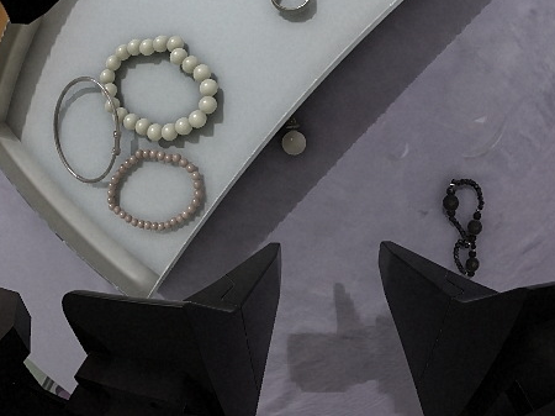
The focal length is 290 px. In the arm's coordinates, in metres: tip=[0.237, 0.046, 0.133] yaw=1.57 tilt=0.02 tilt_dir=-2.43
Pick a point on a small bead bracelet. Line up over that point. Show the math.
Small bead bracelet: at (179, 161)
Where the gripper would land: (322, 203)
Error right in the picture ≈ -0.084 m
Error up in the picture ≈ 0.030 m
Picture right, in the arm's axes = (cos(yaw), sin(yaw)) = (cos(1.57), sin(1.57)) = (0.001, 1.000)
Picture up, in the arm's axes = (-sin(yaw), cos(yaw)) = (-1.000, 0.001)
Move = error right × picture right + error up × picture up = -0.084 × (0.001, 1.000) + 0.030 × (-1.000, 0.001) = (-0.030, -0.084) m
Goal = tip + move = (0.237, 0.046) + (-0.030, -0.084) = (0.207, -0.038) m
Length of the move = √((-0.030)² + (-0.084)²) = 0.089 m
Lined up to begin with (within 0.02 m)? 0.089 ≥ 0.02, so no
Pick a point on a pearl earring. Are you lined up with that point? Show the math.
Pearl earring: at (296, 143)
Where the gripper would land: (322, 203)
Error right in the picture ≈ -0.014 m
Error up in the picture ≈ 0.037 m
Picture right, in the arm's axes = (cos(yaw), sin(yaw)) = (cos(1.57), sin(1.57)) = (0.001, 1.000)
Picture up, in the arm's axes = (-sin(yaw), cos(yaw)) = (-1.000, 0.001)
Move = error right × picture right + error up × picture up = -0.014 × (0.001, 1.000) + 0.037 × (-1.000, 0.001) = (-0.037, -0.014) m
Goal = tip + move = (0.237, 0.046) + (-0.037, -0.014) = (0.200, 0.032) m
Length of the move = √((-0.037)² + (-0.014)²) = 0.040 m
Lined up (within 0.02 m)? 0.040 ≥ 0.02, so no
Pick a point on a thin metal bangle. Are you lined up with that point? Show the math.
Thin metal bangle: at (119, 136)
Where the gripper would land: (322, 203)
Error right in the picture ≈ -0.120 m
Error up in the picture ≈ 0.049 m
Picture right, in the arm's axes = (cos(yaw), sin(yaw)) = (cos(1.57), sin(1.57)) = (0.001, 1.000)
Picture up, in the arm's axes = (-sin(yaw), cos(yaw)) = (-1.000, 0.001)
Move = error right × picture right + error up × picture up = -0.120 × (0.001, 1.000) + 0.049 × (-1.000, 0.001) = (-0.049, -0.120) m
Goal = tip + move = (0.237, 0.046) + (-0.049, -0.120) = (0.188, -0.074) m
Length of the move = √((-0.049)² + (-0.120)²) = 0.130 m
Lined up (within 0.02 m)? 0.130 ≥ 0.02, so no
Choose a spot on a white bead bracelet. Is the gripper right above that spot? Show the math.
White bead bracelet: at (174, 47)
Where the gripper would land: (322, 203)
Error right in the picture ≈ -0.082 m
Error up in the picture ≈ 0.096 m
Picture right, in the arm's axes = (cos(yaw), sin(yaw)) = (cos(1.57), sin(1.57)) = (0.001, 1.000)
Picture up, in the arm's axes = (-sin(yaw), cos(yaw)) = (-1.000, 0.001)
Move = error right × picture right + error up × picture up = -0.082 × (0.001, 1.000) + 0.096 × (-1.000, 0.001) = (-0.096, -0.082) m
Goal = tip + move = (0.237, 0.046) + (-0.096, -0.082) = (0.141, -0.036) m
Length of the move = √((-0.096)² + (-0.082)²) = 0.126 m
Lined up (within 0.02 m)? 0.126 ≥ 0.02, so no
